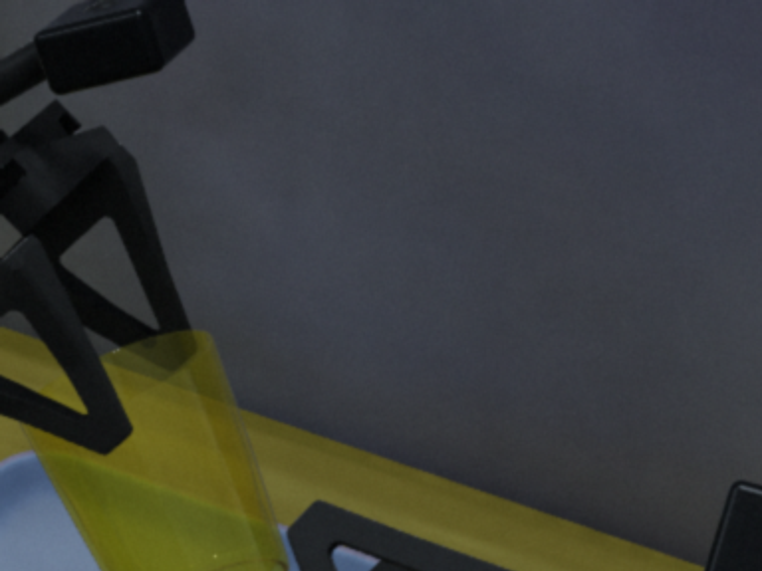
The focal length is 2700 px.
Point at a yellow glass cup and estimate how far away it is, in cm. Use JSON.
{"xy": [179, 538], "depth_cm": 94.7}
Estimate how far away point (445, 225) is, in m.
1.126
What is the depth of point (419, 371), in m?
1.189
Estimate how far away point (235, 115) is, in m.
1.129
